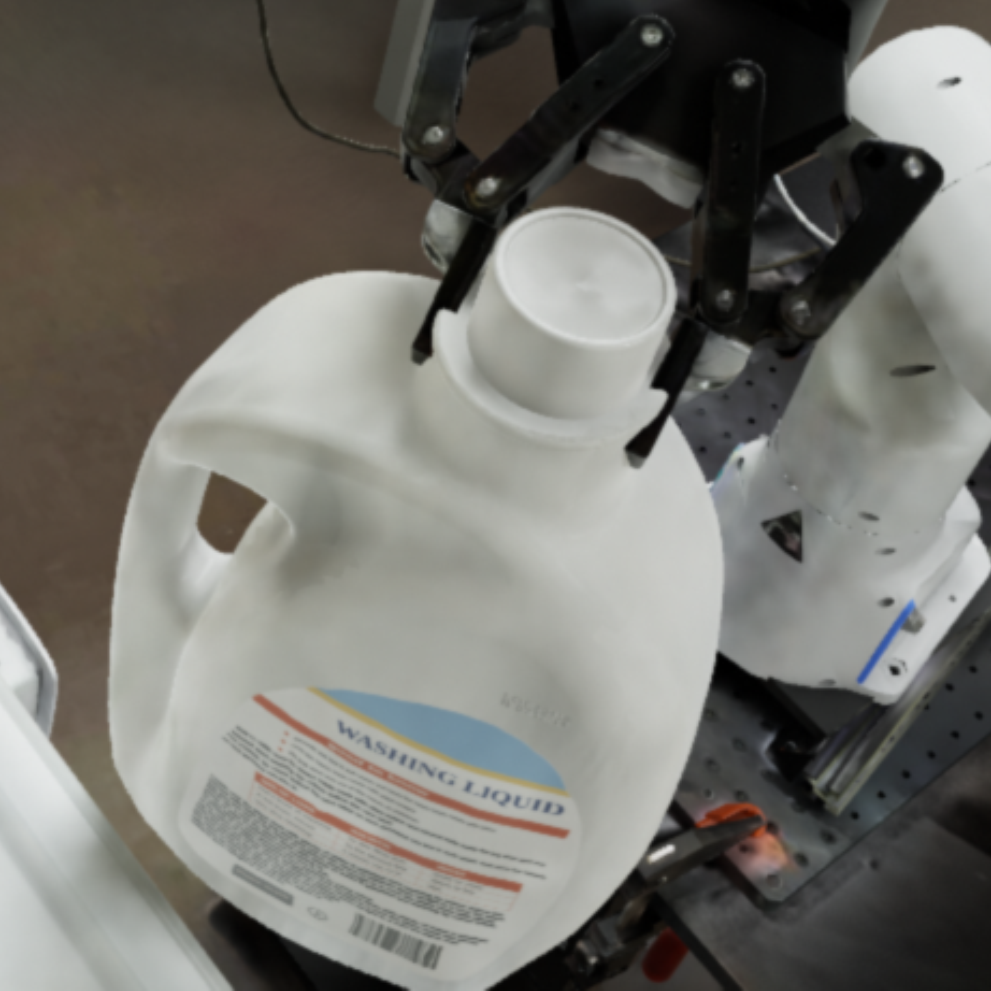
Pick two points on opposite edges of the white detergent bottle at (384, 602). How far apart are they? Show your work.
Real size ≈ 18.3 cm
Edges: (127, 507), (698, 720)
Apparent size = √((698 − 127)² + (720 − 507)²) = 609 px
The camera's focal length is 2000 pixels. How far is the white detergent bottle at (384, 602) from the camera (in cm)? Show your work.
Distance from the camera = focal length × real size ÷ apparent size = 2000 × 18.3 ÷ 609 = 60.1 cm
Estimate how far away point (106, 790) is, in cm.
198.2
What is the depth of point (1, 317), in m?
2.359
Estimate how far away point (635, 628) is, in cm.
51.9
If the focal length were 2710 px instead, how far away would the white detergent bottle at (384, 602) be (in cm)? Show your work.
Distance from the camera = focal length × real size ÷ apparent size = 2710 × 18.3 ÷ 609 = 81.4 cm
